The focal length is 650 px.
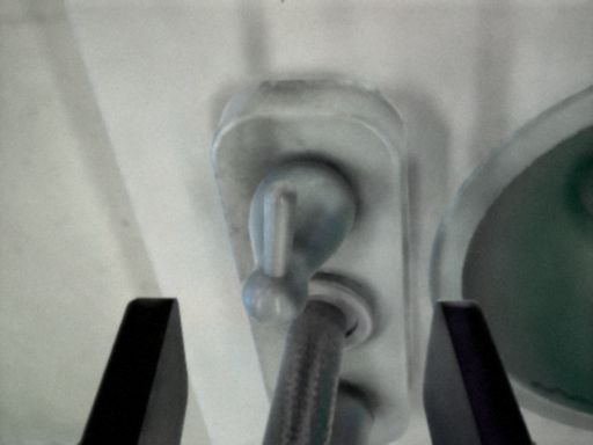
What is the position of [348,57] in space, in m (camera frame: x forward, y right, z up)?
(0.185, 0.015, 0.047)

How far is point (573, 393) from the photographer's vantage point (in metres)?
0.263

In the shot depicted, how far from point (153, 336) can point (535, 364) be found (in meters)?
0.215

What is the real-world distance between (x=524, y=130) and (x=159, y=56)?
0.110 meters

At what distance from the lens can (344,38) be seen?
0.597 feet

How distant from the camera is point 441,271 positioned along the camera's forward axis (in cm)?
22.5

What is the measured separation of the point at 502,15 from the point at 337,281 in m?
0.093

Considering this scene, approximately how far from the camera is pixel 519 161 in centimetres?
19.4

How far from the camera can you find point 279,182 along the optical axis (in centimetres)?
14.4

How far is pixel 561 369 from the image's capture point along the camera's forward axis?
26.9cm

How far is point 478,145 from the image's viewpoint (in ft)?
0.638

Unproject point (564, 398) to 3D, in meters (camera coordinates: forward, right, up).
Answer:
(0.260, 0.107, -0.070)

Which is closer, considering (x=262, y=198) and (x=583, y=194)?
(x=262, y=198)

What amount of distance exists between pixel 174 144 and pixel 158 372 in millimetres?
139

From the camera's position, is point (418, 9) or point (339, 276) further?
point (339, 276)

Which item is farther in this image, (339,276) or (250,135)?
(339,276)

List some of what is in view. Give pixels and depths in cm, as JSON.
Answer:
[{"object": "tap knob", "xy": [300, 216], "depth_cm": 17.1}]

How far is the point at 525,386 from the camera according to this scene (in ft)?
0.836
